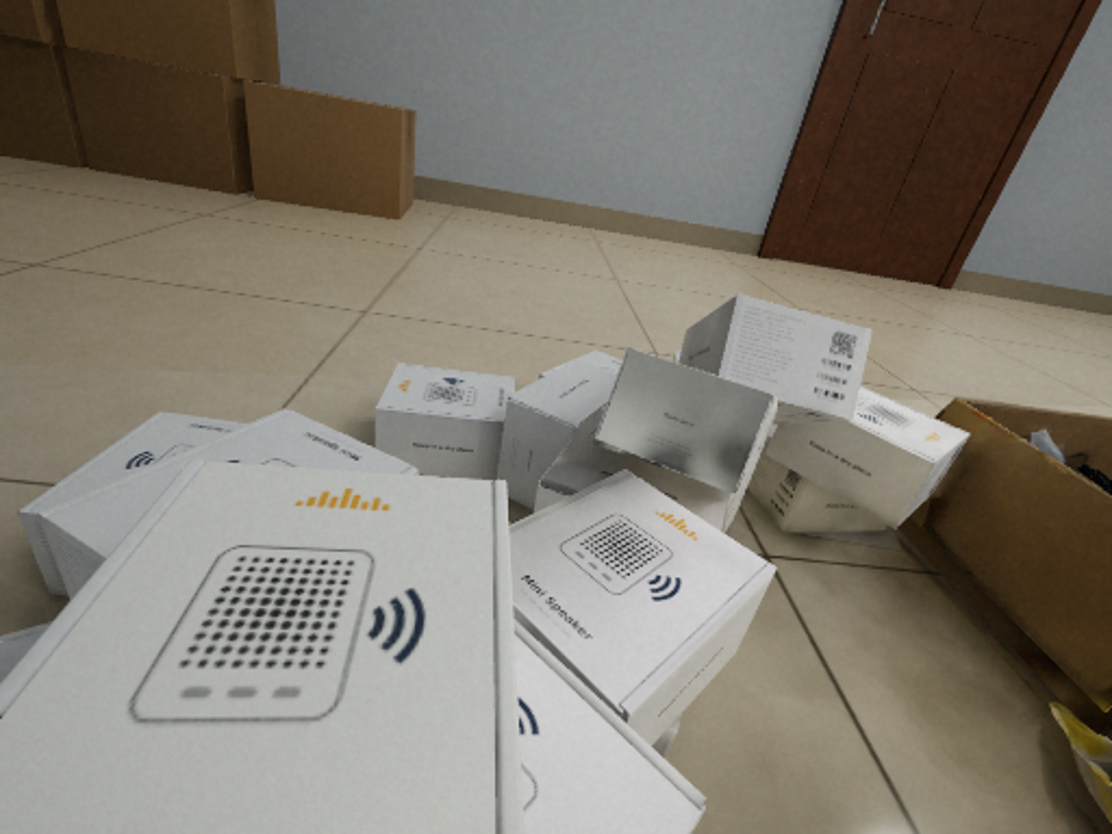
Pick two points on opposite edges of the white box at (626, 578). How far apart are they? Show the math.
Actual size ≈ 15.8 cm
Edge pixels: (547, 507), (724, 666)
Size in pixels = √((724 − 547)² + (666 − 507)²) = 238 px
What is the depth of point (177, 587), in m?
0.164
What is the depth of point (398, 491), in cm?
22.1
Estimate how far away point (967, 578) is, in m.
0.619
